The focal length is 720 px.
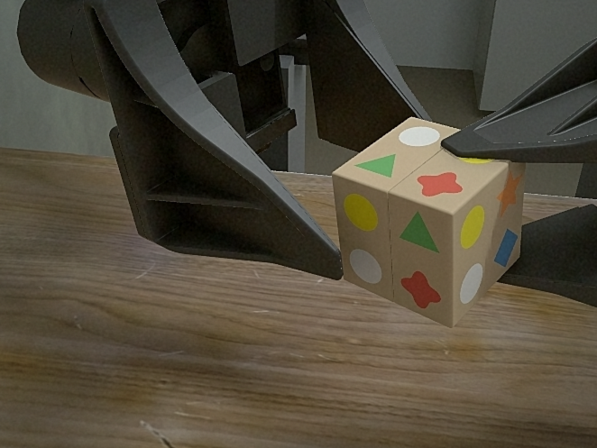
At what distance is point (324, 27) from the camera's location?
0.305 meters

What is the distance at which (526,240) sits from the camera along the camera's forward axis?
290 mm

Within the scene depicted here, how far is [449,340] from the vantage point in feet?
1.326

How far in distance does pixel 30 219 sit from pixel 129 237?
7.7cm

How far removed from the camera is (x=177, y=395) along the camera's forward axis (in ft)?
1.207

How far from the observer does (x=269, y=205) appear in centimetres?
25.1

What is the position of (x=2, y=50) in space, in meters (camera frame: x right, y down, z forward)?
(-0.506, -0.296, 1.222)

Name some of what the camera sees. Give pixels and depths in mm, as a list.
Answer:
- puzzle cube (458, 217): 228 mm

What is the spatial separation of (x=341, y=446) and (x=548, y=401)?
11.1 cm

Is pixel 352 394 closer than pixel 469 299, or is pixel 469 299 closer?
pixel 469 299

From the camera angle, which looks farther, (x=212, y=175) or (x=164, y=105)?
(x=212, y=175)

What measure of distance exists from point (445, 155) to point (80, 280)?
10.86 inches

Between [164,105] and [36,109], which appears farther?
[36,109]

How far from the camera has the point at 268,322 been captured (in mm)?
416

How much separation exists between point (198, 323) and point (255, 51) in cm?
17.8

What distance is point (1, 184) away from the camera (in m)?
0.546

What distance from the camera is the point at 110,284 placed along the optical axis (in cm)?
44.4

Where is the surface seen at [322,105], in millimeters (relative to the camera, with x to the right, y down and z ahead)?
(11, -55, 332)
